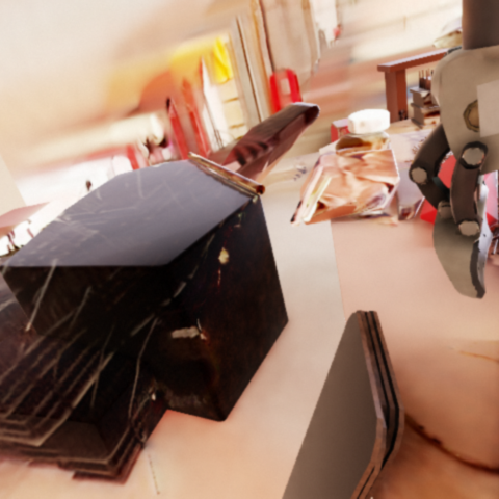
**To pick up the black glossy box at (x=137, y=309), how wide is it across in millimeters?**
around 722 mm

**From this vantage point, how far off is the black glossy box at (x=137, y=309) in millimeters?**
around 812 mm

